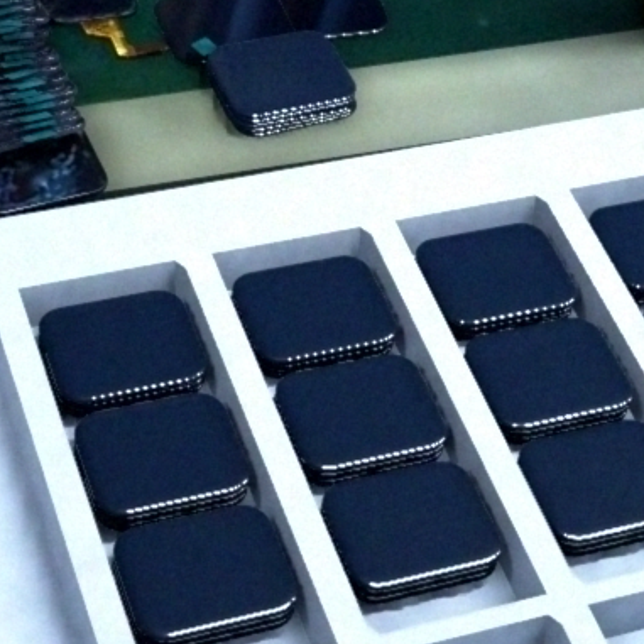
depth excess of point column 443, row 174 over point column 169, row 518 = 3.5 inches
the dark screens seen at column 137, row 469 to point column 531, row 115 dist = 8.5 inches
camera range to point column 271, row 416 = 23.4 inches
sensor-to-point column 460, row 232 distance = 26.2 inches
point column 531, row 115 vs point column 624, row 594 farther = point column 531, row 115
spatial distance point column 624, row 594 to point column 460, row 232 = 5.8 inches
